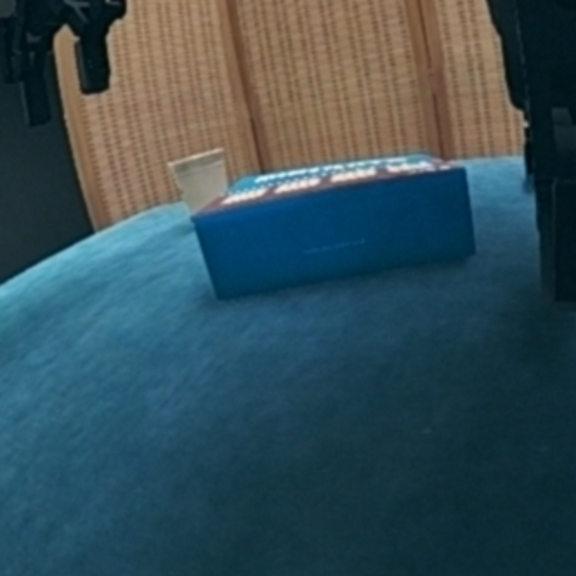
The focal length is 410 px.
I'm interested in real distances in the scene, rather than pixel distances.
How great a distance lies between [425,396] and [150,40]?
96.3cm

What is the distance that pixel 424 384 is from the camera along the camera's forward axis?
0.14 metres

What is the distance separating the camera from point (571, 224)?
85 mm

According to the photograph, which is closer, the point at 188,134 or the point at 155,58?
the point at 155,58

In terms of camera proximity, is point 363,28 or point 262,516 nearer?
point 262,516

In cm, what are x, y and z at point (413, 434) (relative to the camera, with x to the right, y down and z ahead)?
(3.7, 4.6, 11.7)

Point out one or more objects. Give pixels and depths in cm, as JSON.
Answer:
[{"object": "blue cookie box", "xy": [250, 255], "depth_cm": 24.7}]

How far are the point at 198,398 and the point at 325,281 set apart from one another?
111mm

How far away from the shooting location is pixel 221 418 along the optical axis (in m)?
0.15

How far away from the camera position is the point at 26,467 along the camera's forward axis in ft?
0.48

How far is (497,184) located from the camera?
1.226 feet

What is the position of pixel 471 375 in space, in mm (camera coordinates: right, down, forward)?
(63, 32, 133)

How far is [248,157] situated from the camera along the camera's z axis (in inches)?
41.88

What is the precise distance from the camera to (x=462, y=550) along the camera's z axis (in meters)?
0.08

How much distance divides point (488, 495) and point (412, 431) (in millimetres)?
34

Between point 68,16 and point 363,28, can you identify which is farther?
point 363,28

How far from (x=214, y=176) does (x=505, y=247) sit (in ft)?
1.16

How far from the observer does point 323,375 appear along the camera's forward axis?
0.16 m
